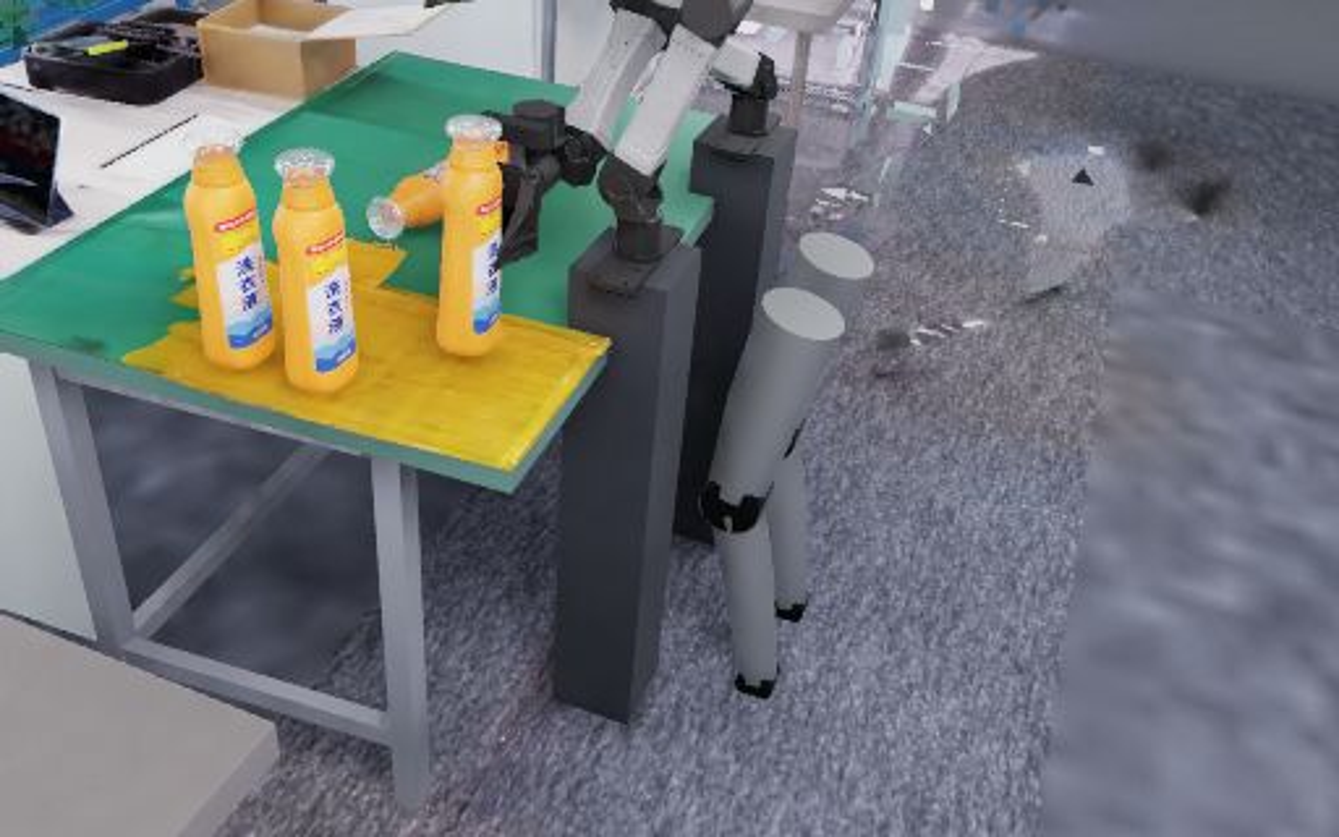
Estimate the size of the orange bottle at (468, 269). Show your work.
Physical span ≈ 25.7 cm
Edges: (467, 355), (471, 151)
Span in the image = sqrt((471 - 467)^2 + (355 - 151)^2) = 204 px
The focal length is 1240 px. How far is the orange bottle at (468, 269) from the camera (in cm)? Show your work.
Depth = focal length * physical span / span in the image = 1240 * 25.7 / 204 = 156.2 cm
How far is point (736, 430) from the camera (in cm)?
185.8
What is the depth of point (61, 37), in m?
2.34
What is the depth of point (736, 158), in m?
2.01
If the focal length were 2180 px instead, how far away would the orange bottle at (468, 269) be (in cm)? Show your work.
Depth = focal length * physical span / span in the image = 2180 * 25.7 / 204 = 274.6 cm
